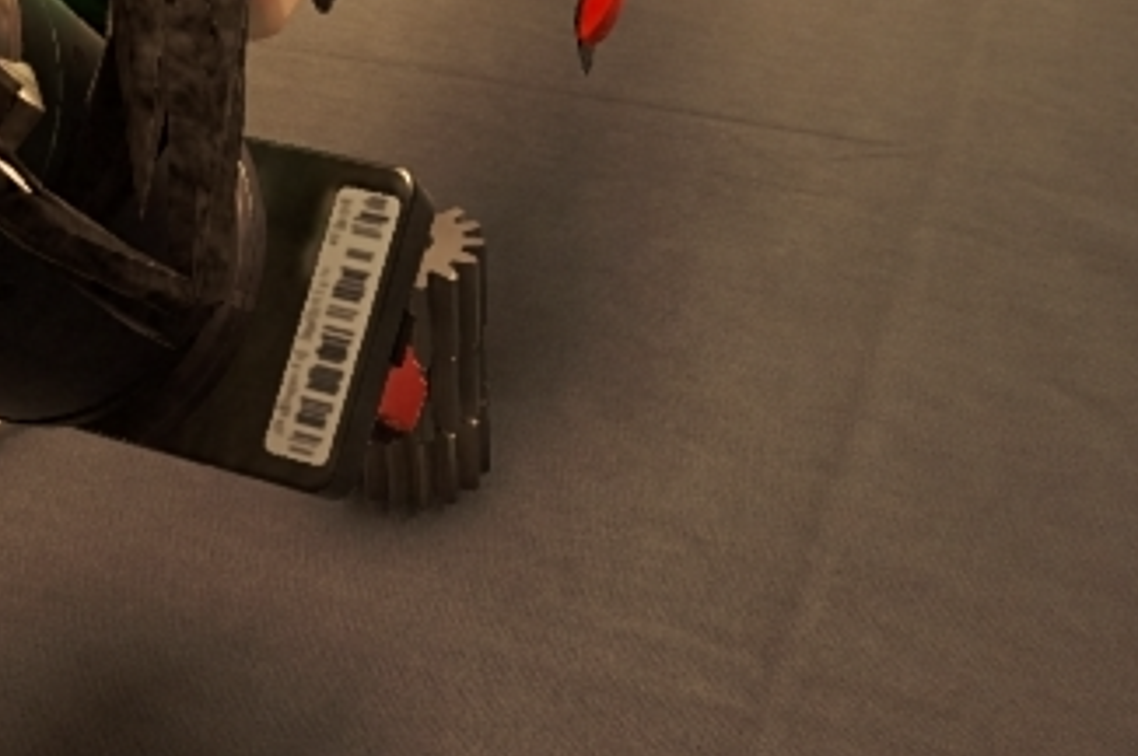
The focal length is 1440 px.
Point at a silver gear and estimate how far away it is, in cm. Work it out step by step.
Pixel: (407, 477)
Opposite edges: (364, 495), (489, 436)
Apparent span = sqrt((489 - 364)^2 + (495 - 436)^2) = 138 px
Physical span: about 3.9 cm
Distance = focal length * physical span / apparent span = 1440 * 3.9 / 138 = 40.7 cm
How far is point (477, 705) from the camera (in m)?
0.35
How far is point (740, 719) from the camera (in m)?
0.35
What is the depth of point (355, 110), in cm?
57.8
